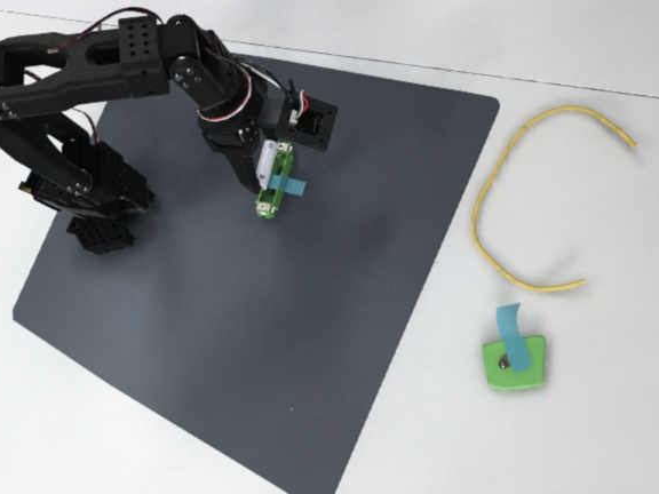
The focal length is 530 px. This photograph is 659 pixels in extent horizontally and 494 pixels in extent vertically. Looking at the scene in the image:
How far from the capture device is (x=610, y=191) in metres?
0.472

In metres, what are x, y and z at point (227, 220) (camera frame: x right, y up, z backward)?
(-0.112, 0.029, -0.570)

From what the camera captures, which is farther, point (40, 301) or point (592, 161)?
point (40, 301)

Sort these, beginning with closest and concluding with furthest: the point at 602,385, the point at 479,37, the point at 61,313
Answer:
the point at 602,385, the point at 479,37, the point at 61,313

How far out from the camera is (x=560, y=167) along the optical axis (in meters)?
0.491

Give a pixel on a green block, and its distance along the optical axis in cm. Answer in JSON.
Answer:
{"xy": [514, 363], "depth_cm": 44.1}

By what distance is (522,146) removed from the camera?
506 millimetres

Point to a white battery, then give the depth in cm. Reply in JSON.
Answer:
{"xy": [268, 158], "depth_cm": 52.6}

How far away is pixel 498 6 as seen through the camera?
56.1 cm

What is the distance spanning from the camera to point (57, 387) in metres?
0.565

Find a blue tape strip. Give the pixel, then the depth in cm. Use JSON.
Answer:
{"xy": [294, 189], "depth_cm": 55.8}

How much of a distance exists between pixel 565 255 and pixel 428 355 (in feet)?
0.474

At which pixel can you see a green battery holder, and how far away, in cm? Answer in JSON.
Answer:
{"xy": [267, 209], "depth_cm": 54.3}

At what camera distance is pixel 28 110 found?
0.369 m

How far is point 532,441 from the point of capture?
42.8 centimetres

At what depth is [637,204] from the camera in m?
0.463

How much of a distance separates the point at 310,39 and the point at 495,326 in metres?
0.384

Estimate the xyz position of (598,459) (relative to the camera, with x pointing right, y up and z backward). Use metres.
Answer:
(0.203, -0.160, -0.413)

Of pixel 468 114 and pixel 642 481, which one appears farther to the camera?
pixel 468 114

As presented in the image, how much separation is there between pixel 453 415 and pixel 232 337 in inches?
8.66

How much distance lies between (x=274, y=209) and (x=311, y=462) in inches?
9.69
